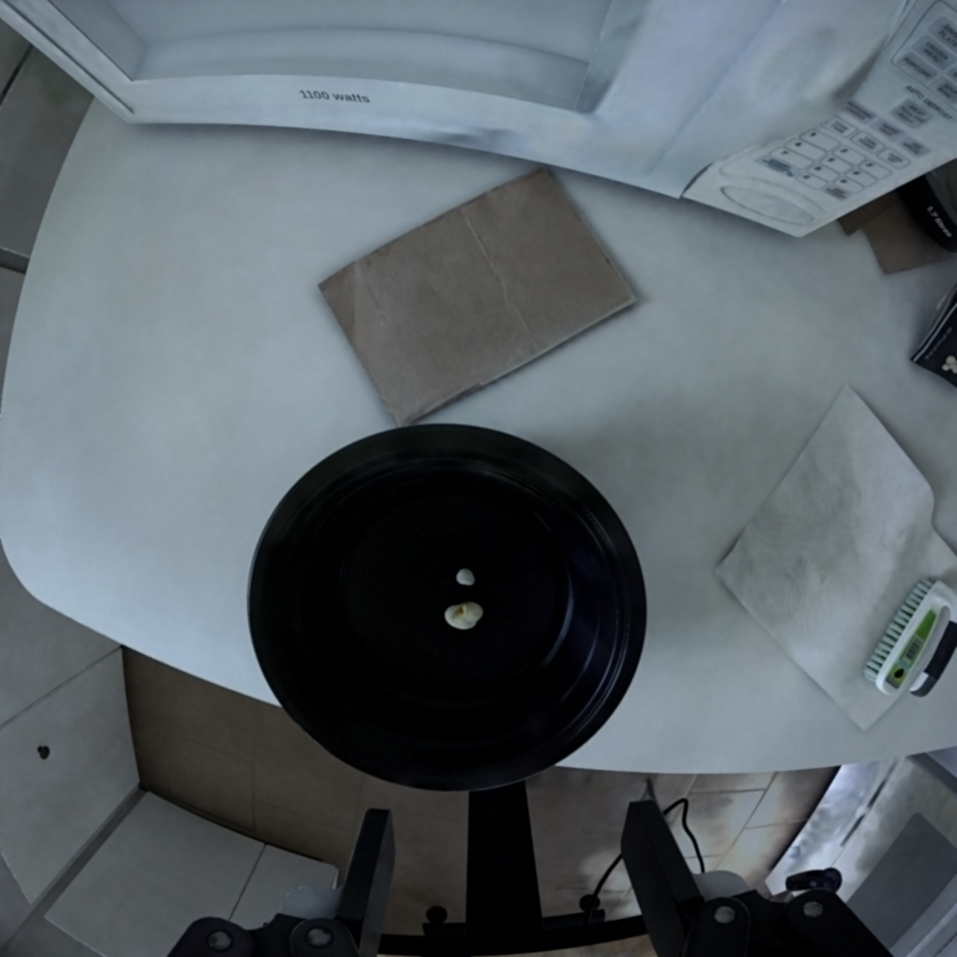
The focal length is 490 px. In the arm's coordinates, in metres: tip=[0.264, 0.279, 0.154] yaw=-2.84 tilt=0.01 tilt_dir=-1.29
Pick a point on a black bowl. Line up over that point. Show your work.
Black bowl: at (425, 715)
Going straight down, the gripper lands at: (495, 624)
Gap right in the picture ≈ -0.038 m
Gap up in the picture ≈ -0.052 m
Picture right, in the arm's axes = (cos(yaw), sin(yaw)) = (cos(-2.84), sin(-2.84)) = (-0.955, -0.297)
Picture up, in the arm's axes = (-sin(yaw), cos(yaw)) = (0.297, -0.955)
Move = gap right × picture right + gap up × picture up = -0.038 × (-0.955, -0.297) + (-0.052) × (0.297, -0.955) = (0.021, 0.061) m
New position = tip + move = (0.264, 0.279) + (0.021, 0.061) = (0.285, 0.340) m
Length of the move = √(0.021² + 0.061²) = 0.065 m
Lined up already (within 0.02 m)? 0.065 ≥ 0.02, so no
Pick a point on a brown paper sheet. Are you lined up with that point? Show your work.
Brown paper sheet: at (459, 327)
Going straight down, the gripper lands at: (495, 624)
Gap right in the picture ≈ -0.020 m
Gap up in the picture ≈ 0.163 m
Picture right, in the arm's axes = (cos(yaw), sin(yaw)) = (cos(-2.84), sin(-2.84)) = (-0.955, -0.297)
Picture up, in the arm's axes = (-sin(yaw), cos(yaw)) = (0.297, -0.955)
Move = gap right × picture right + gap up × picture up = -0.020 × (-0.955, -0.297) + 0.163 × (0.297, -0.955) = (0.068, -0.150) m
New position = tip + move = (0.264, 0.279) + (0.068, -0.150) = (0.332, 0.129) m
Length of the move = √(0.068² + (-0.150)²) = 0.165 m
Lined up (within 0.02 m)? 0.165 ≥ 0.02, so no
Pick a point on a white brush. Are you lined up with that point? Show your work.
White brush: at (907, 646)
Going straight down, the gripper lands at: (495, 624)
Gap right in the picture ≈ 0.346 m
Gap up in the picture ≈ -0.065 m
Picture right, in the arm's axes = (cos(yaw), sin(yaw)) = (cos(-2.84), sin(-2.84)) = (-0.955, -0.297)
Picture up, in the arm's axes = (-sin(yaw), cos(yaw)) = (0.297, -0.955)
Move = gap right × picture right + gap up × picture up = 0.346 × (-0.955, -0.297) + (-0.065) × (0.297, -0.955) = (-0.350, -0.041) m
New position = tip + move = (0.264, 0.279) + (-0.350, -0.041) = (-0.086, 0.238) m
Length of the move = √((-0.350)² + (-0.041)²) = 0.352 m
Lined up (within 0.02 m)? 0.352 ≥ 0.02, so no
